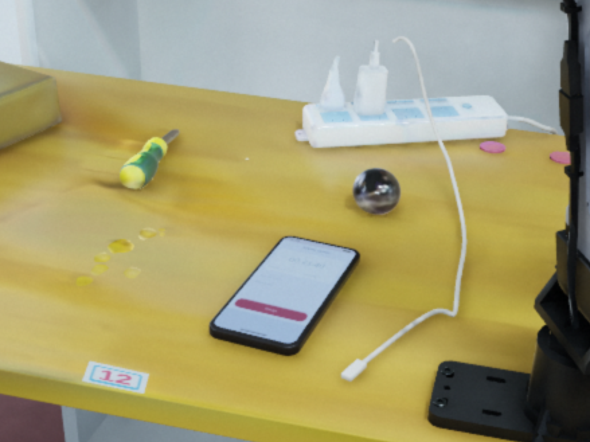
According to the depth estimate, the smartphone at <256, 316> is 0.817 m from the camera.
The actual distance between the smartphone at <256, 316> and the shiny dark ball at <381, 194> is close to 0.223 m.
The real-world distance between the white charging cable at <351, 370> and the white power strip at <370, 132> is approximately 0.432 m.
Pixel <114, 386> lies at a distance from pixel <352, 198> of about 0.369 m.
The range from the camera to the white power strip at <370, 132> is 1.134 m.
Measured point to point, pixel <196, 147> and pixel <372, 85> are 0.212 m apart.
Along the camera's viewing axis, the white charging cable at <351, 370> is 0.763 m out.
